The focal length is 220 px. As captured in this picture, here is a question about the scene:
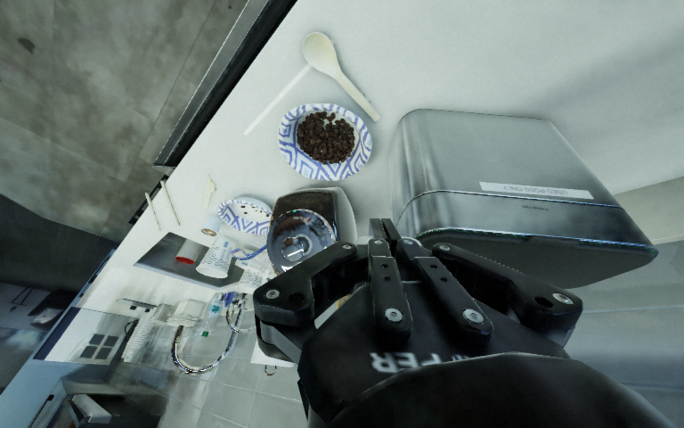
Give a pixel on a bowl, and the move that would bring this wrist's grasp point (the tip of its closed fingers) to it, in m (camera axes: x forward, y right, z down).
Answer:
(239, 218), offset (0.430, -0.306, -0.002)

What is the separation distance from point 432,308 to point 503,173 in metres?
0.245

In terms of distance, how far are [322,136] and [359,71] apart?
113 mm

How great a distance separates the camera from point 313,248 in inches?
15.21

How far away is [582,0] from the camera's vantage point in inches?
9.07

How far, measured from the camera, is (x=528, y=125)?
319 mm

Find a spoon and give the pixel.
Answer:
(313, 53)

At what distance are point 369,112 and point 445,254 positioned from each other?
11.30 inches

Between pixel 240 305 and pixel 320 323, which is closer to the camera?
pixel 320 323

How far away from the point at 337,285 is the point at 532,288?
8.7 centimetres

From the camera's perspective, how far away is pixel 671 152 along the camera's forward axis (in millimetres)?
358

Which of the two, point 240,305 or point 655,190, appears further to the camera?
point 240,305

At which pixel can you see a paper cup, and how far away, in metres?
(210, 267), 0.645 metres

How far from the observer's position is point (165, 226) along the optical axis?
710 millimetres

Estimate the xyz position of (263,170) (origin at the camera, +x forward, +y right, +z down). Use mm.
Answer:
(469, -166, -91)

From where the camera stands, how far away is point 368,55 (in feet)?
0.937

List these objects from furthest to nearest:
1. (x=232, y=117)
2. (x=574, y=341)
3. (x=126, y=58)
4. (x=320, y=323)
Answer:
1. (x=126, y=58)
2. (x=320, y=323)
3. (x=574, y=341)
4. (x=232, y=117)

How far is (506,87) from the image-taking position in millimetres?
302

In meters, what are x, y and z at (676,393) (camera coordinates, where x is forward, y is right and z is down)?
(0.313, 0.470, 0.252)

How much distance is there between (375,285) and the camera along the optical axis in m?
0.084
